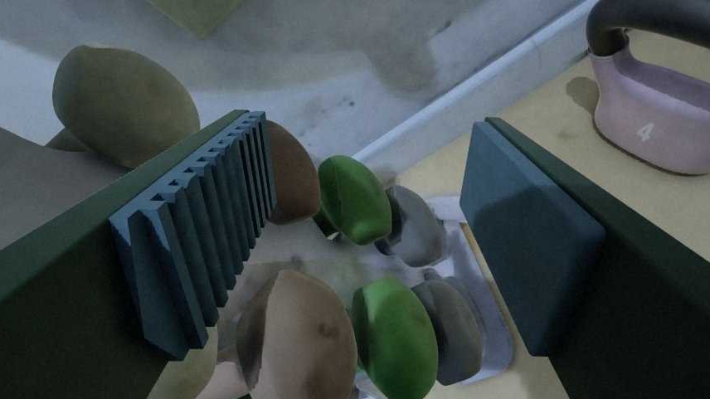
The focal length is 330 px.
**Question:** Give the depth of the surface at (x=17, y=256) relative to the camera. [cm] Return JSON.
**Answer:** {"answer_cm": 3.2}

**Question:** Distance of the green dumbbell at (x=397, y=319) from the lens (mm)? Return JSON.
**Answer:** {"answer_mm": 208}

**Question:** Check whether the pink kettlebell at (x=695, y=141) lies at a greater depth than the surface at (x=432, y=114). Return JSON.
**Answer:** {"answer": false}

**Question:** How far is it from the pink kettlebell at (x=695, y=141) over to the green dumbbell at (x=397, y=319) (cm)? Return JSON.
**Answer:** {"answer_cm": 29.6}

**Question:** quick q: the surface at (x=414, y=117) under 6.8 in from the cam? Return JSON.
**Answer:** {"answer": false}

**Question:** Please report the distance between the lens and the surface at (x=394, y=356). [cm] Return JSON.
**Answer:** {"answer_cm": 19.5}

